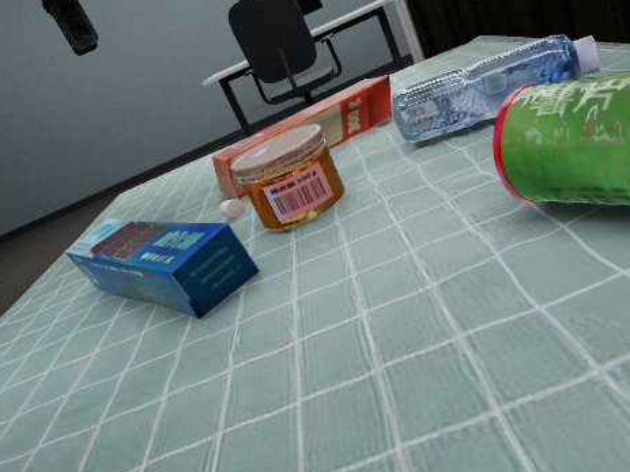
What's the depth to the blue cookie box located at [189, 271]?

35 cm

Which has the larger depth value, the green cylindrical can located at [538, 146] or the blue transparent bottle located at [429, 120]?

the blue transparent bottle

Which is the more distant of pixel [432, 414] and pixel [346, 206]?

pixel [346, 206]

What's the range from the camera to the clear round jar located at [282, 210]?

43 cm

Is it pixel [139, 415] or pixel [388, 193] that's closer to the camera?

pixel [139, 415]

